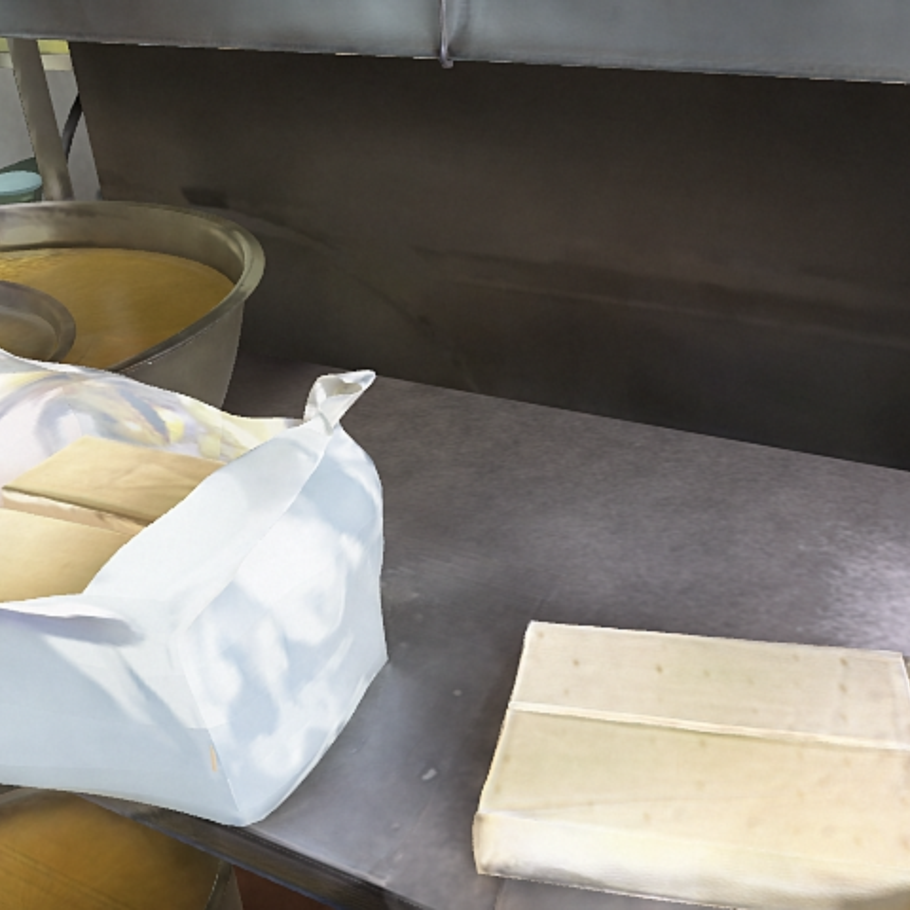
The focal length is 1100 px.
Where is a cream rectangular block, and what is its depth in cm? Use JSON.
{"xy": [709, 833], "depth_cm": 53.0}
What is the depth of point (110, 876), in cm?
111.2
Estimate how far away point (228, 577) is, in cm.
50.8
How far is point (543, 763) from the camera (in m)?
0.573
